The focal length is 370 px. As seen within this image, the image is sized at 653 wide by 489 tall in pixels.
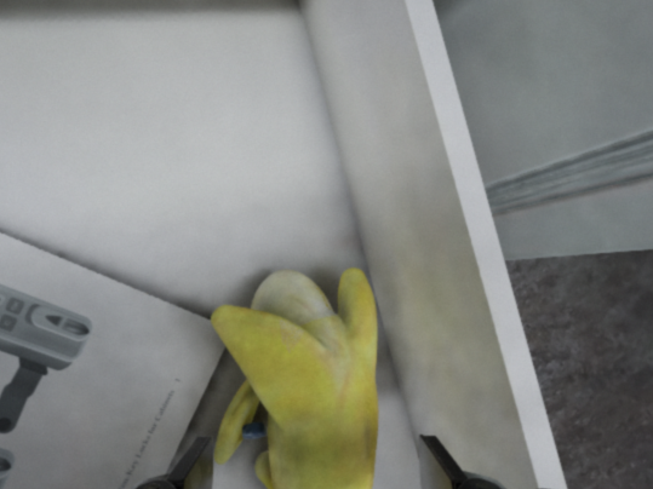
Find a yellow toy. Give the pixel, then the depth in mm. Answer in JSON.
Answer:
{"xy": [308, 449], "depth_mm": 152}

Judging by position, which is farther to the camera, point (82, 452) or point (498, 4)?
point (498, 4)

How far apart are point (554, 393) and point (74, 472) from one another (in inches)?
55.28

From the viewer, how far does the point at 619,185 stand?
0.671ft

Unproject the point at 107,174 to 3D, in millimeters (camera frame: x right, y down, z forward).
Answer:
(-113, -36, 186)

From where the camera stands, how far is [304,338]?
0.157m

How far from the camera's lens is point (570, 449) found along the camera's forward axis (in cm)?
122.5

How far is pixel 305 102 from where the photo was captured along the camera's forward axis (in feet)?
0.749

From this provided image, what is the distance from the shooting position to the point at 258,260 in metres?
0.209

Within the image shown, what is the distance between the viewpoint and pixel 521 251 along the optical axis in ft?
0.890

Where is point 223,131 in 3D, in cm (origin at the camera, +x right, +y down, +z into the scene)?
(-5.9, -6.5, 20.9)

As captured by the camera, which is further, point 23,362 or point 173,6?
point 173,6

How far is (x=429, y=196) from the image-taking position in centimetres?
16.3

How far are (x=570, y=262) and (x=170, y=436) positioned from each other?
1.448 m

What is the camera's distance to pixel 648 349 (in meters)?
1.401

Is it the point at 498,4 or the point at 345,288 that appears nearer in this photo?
the point at 345,288

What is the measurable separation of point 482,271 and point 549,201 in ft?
0.437

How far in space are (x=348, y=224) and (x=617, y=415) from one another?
1578mm
